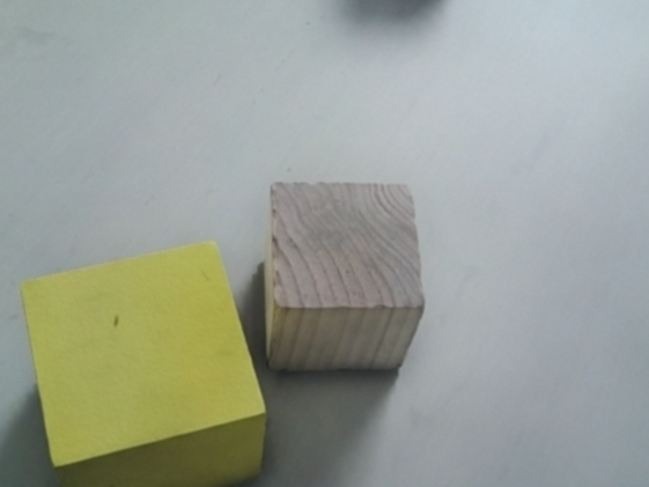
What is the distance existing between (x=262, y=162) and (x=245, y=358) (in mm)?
130

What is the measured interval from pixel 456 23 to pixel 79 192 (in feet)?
0.627

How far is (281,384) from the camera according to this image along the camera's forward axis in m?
0.335

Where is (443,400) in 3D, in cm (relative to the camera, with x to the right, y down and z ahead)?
(4.3, 5.7, 33.7)

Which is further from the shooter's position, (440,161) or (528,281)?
(440,161)

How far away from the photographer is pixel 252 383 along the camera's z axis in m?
0.270

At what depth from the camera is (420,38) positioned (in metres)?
0.431

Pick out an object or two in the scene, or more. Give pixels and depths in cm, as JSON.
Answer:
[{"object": "grey brown wooden cube", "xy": [327, 277], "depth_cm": 30.3}, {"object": "yellow cube", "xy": [166, 390], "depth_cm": 26.7}]

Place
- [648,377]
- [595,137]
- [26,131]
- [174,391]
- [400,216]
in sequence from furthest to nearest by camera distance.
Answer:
[595,137] → [26,131] → [648,377] → [400,216] → [174,391]

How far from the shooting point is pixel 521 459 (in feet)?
1.077

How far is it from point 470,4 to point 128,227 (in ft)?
0.652

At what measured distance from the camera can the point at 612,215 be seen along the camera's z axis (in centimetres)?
38.8

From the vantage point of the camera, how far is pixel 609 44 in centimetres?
44.1

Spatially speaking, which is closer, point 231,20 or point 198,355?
point 198,355

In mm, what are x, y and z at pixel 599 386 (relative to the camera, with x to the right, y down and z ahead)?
(104, 54, 346)

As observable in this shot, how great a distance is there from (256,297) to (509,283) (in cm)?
10.0

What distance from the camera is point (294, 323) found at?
12.00 inches

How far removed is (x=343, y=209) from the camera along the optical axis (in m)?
0.317
